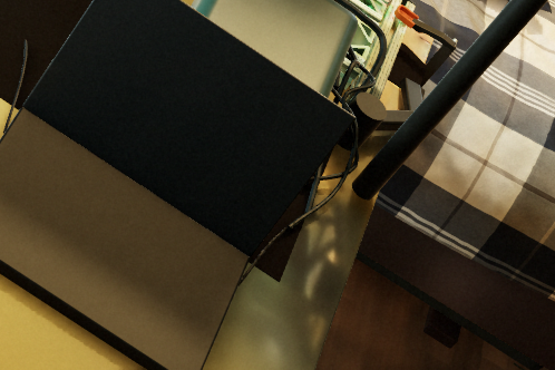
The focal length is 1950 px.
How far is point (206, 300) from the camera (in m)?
2.33
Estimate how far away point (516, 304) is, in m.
3.28
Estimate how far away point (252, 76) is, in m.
2.33
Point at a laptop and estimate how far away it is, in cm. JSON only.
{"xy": [243, 135], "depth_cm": 236.0}
